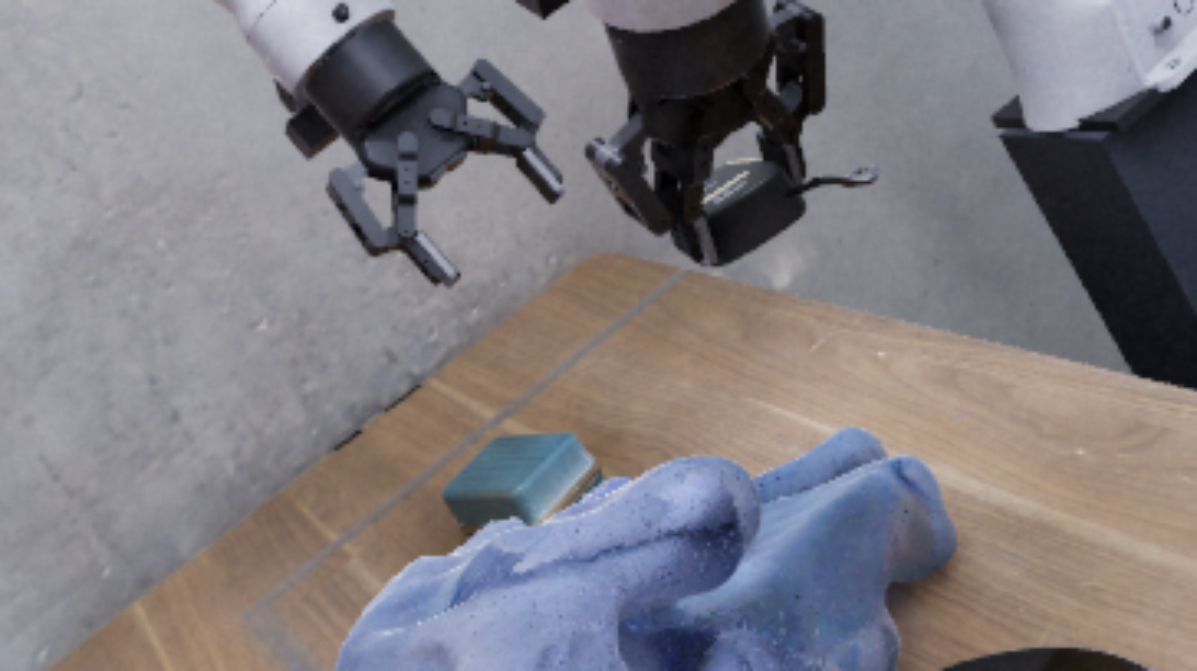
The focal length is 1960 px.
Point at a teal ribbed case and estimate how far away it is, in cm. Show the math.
Location: (540, 462)
Edges: (470, 525), (565, 431)
Size in the image = √((565 − 470)² + (525 − 431)²) = 134 px
Physical size ≈ 10.4 cm
Distance = focal length × physical size ÷ size in the image = 1960 × 10.4 ÷ 134 = 152.1 cm
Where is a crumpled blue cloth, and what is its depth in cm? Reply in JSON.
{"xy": [498, 666], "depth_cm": 93.3}
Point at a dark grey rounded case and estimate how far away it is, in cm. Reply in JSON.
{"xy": [738, 192], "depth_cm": 99.9}
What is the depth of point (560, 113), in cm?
193.9
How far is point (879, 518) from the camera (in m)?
1.070
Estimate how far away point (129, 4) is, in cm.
178.2
